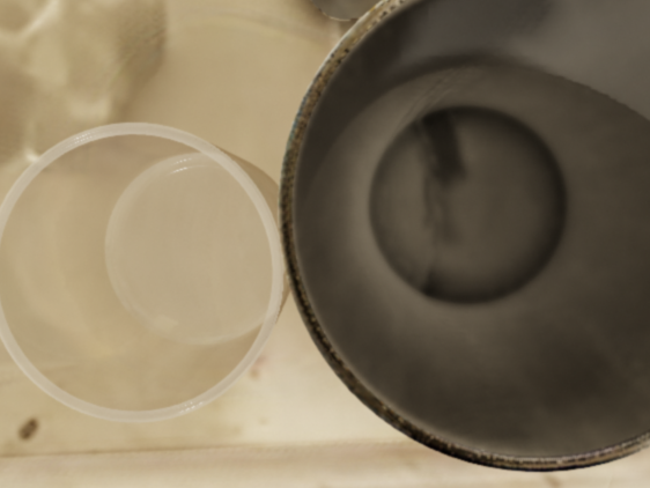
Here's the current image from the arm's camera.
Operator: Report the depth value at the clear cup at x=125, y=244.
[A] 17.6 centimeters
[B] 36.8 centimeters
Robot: B
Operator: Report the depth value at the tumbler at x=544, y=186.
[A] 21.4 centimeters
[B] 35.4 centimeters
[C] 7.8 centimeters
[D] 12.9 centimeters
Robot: B
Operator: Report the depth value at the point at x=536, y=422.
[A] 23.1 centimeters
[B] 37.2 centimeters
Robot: A
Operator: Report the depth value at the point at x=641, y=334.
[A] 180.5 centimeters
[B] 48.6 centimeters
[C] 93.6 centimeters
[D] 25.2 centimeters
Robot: D
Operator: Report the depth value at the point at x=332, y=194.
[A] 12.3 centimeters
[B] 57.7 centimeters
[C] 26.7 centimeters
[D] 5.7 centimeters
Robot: C
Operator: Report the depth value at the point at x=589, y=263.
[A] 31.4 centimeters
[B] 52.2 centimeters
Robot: A
